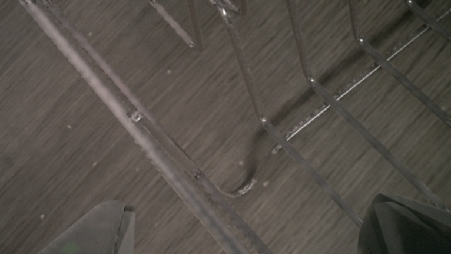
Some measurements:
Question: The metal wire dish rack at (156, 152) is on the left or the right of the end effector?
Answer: From what I can see, left.

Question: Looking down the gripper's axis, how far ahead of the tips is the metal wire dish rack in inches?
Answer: Looks like 2.6 in.

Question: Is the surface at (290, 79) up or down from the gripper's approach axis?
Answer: It's down in the gripper's frame.

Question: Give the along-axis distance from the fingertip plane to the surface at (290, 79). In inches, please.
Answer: The surface at (290, 79) is 7.6 in ahead.

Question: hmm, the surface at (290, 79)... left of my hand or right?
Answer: Confirmed: right.

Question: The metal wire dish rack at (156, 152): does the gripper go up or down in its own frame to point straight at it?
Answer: It's down in the gripper's frame.

